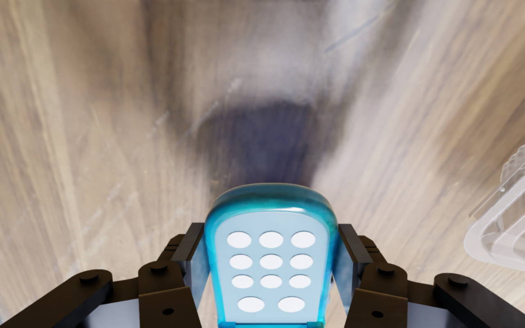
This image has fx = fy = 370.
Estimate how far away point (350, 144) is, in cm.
16.6
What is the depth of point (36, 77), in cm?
14.9
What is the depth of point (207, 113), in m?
0.158
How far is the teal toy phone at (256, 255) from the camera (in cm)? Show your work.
Physical size ≈ 5.0 cm
Edge pixels: (208, 255), (334, 255)
Size in the image = 334 - 208 = 126 px
Distance = focal length × physical size / size in the image = 370 × 5.0 / 126 = 14.7 cm
